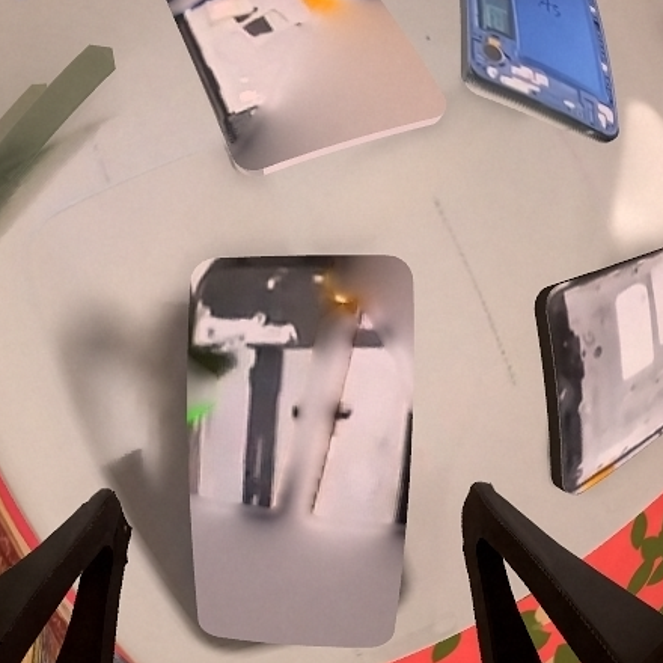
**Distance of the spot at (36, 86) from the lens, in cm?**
roughly 11.8 cm

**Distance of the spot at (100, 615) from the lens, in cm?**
roughly 7.1 cm

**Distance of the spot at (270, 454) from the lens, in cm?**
roughly 12.8 cm

